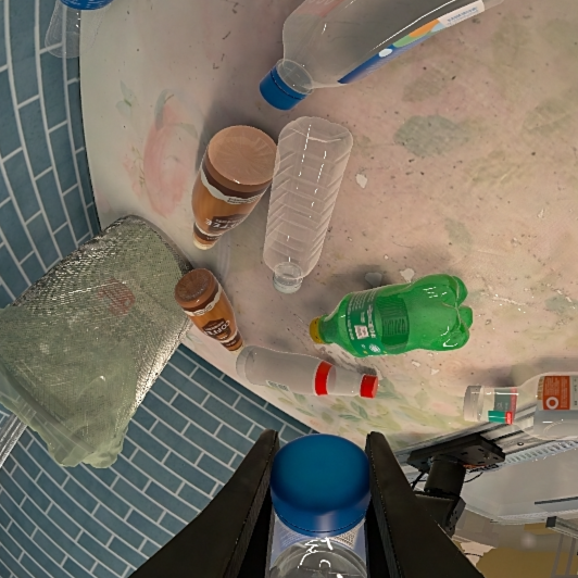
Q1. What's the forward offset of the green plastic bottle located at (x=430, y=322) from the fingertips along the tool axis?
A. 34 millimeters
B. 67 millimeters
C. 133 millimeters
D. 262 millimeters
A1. C. 133 millimeters

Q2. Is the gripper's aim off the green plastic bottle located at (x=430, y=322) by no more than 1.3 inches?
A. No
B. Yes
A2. A. No

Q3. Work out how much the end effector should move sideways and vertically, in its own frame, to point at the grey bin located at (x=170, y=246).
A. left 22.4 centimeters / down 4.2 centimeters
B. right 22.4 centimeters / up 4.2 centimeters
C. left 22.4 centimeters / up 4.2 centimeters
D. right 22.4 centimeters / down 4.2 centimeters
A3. A. left 22.4 centimeters / down 4.2 centimeters

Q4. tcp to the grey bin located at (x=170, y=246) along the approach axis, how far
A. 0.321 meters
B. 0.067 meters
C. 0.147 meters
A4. A. 0.321 meters

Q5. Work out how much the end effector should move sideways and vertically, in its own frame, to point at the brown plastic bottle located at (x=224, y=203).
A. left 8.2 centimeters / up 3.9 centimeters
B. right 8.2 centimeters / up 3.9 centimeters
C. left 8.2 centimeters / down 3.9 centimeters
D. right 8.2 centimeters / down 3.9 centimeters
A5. A. left 8.2 centimeters / up 3.9 centimeters

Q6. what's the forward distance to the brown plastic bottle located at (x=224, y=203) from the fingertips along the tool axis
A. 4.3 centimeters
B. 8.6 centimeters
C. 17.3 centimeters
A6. C. 17.3 centimeters

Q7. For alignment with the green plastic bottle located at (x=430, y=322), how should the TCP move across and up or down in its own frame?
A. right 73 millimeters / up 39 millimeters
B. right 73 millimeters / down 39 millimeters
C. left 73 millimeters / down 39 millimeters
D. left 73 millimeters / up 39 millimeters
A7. B. right 73 millimeters / down 39 millimeters

